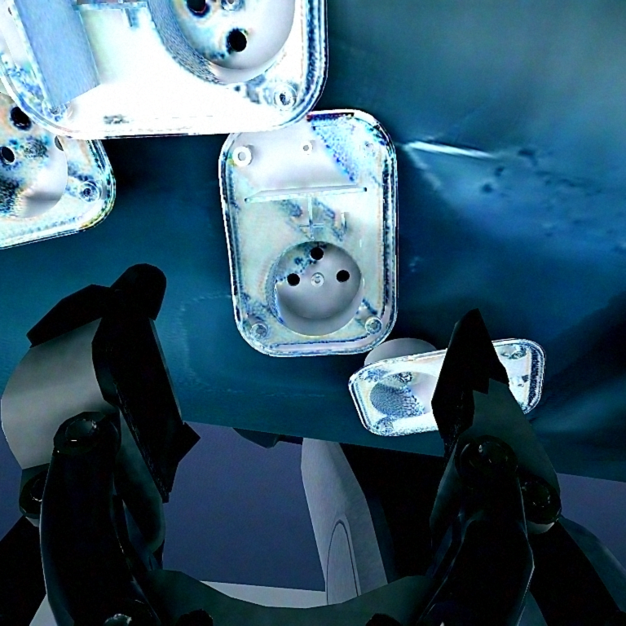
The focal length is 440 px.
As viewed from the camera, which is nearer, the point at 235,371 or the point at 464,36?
the point at 464,36

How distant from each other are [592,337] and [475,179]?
10.6 cm

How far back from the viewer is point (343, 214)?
142 mm

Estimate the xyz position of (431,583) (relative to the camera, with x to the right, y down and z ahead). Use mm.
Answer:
(17, 39, 64)

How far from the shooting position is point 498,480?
0.246 feet

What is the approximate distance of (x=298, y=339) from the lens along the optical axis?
0.520ft

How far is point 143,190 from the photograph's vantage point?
0.15m

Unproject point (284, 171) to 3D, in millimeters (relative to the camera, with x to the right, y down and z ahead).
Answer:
(-9, -46, 141)

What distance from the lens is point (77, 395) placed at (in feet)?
0.27

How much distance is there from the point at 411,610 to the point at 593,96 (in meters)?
0.15

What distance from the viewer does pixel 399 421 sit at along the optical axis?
21.2 centimetres

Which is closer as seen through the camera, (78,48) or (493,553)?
(493,553)

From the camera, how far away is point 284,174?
142 mm

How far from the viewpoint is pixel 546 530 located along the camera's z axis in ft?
0.27

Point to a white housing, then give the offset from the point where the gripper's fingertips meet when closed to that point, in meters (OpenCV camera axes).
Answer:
(290, 200), offset (-0.007, -0.039, 0.011)

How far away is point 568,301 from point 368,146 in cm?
11.5

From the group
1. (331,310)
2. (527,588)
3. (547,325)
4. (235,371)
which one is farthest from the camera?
(235,371)

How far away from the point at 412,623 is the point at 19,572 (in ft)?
0.22
